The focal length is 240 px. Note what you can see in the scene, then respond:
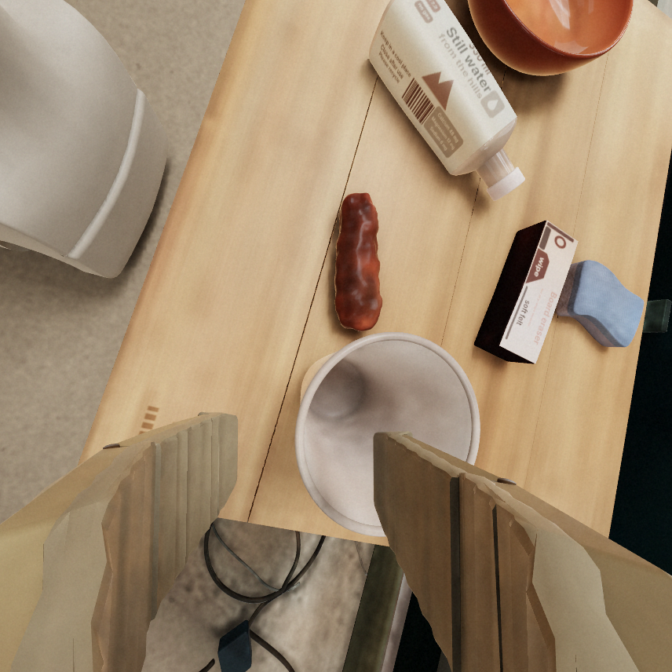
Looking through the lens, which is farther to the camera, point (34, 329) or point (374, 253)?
point (34, 329)

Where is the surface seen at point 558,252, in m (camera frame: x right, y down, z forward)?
(0.239, -0.095, 0.296)

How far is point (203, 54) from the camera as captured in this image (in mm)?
607

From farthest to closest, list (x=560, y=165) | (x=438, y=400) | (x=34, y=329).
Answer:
(x=34, y=329)
(x=560, y=165)
(x=438, y=400)

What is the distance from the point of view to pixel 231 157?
21.8cm

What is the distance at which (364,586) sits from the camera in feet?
2.44

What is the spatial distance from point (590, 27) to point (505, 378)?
0.44 metres

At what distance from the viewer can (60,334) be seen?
19.99 inches

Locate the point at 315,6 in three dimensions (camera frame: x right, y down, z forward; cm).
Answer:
(-2.6, -34.6, 24.4)

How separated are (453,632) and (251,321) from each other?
8.43 inches

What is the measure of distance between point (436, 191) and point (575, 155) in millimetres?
225

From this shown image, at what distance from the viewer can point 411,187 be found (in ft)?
0.91

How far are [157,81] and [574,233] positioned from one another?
3.206ft

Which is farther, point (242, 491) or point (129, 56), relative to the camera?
point (129, 56)

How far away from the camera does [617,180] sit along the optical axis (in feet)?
1.23

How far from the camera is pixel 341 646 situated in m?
0.72

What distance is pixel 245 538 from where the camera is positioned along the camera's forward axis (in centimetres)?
64.1

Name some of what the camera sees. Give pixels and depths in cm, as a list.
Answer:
- reddish brown bumpy bar (352, 246): 22.3 cm
- white bottle (432, 89): 23.9 cm
- blue grey sponge (584, 294): 32.4 cm
